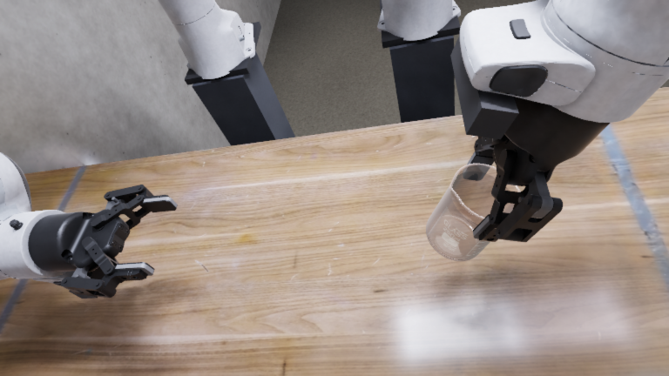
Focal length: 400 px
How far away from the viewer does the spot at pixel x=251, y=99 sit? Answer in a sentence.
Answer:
The distance between the lens and the spot at pixel x=251, y=99 is 104.0 centimeters.
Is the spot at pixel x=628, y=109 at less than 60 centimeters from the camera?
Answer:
yes
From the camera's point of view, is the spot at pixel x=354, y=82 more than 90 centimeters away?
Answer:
yes
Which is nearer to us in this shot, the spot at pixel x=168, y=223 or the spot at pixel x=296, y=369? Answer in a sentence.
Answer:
For the spot at pixel x=168, y=223 versus the spot at pixel x=296, y=369, closer to the camera is the spot at pixel x=296, y=369.
